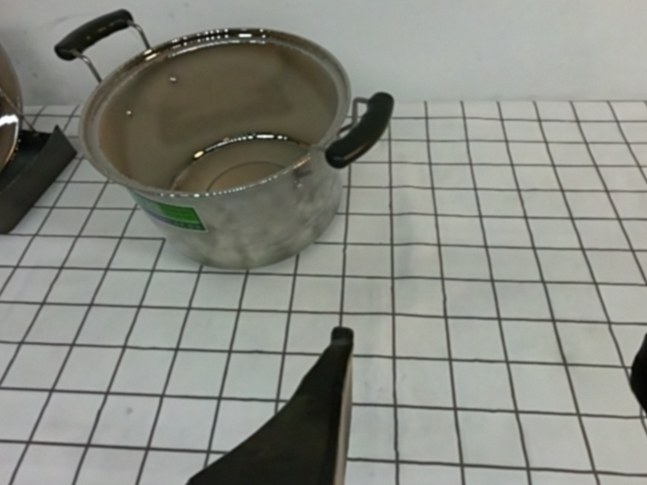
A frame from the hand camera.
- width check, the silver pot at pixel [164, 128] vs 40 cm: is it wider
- no
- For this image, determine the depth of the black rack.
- about 42.5 cm
